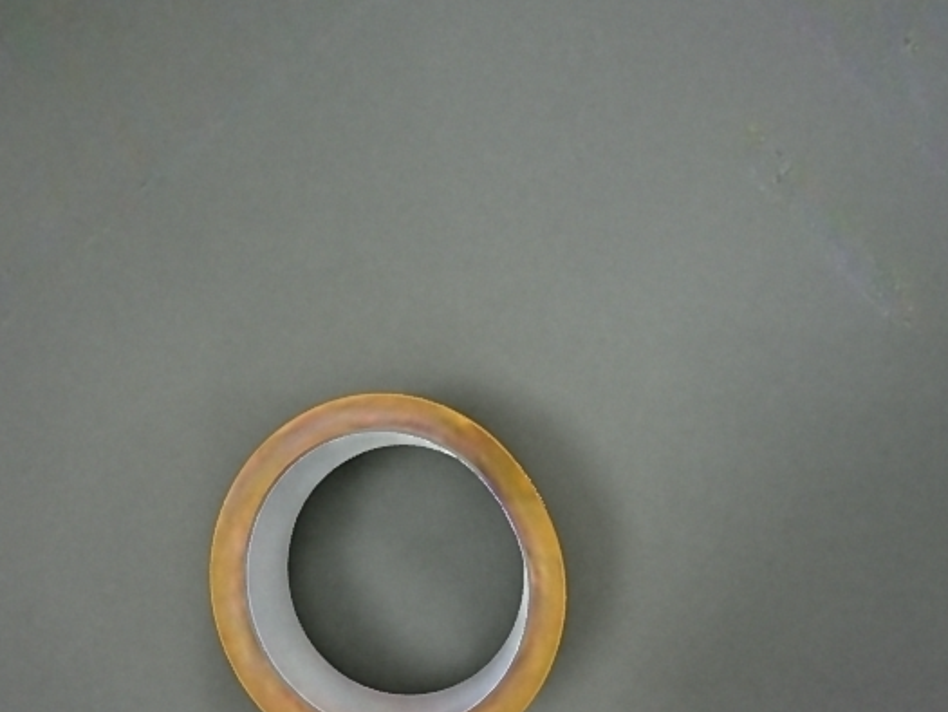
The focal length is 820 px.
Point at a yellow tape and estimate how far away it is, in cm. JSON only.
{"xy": [291, 700], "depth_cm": 21.1}
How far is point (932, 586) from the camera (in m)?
0.251
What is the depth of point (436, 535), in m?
0.255
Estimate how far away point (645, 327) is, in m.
0.260
